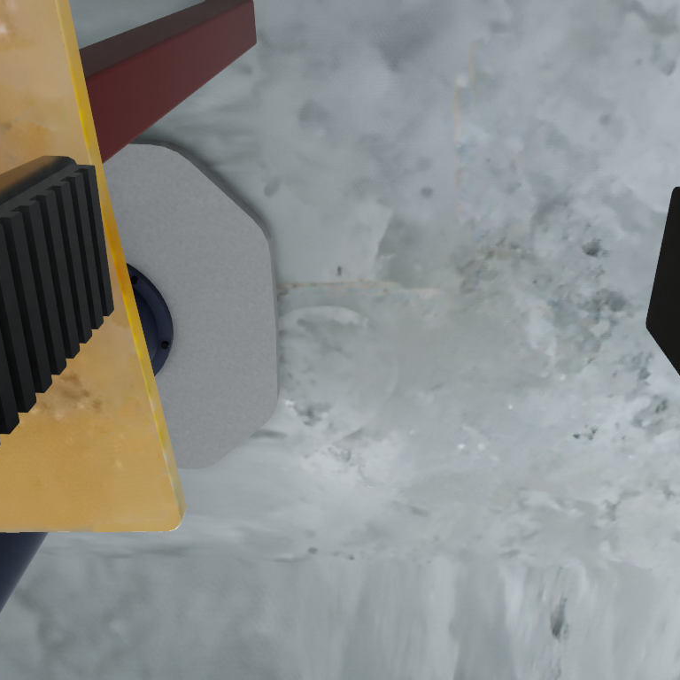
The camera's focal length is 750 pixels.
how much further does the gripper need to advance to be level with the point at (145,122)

16.2 inches

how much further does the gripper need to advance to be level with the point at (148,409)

3.1 inches

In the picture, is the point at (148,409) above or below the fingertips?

below

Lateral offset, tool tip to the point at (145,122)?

left: 6.6 inches

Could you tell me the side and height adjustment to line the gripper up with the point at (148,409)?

left: 2.8 inches and down: 3.2 inches

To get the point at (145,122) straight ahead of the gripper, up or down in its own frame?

down

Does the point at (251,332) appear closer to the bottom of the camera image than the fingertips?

yes

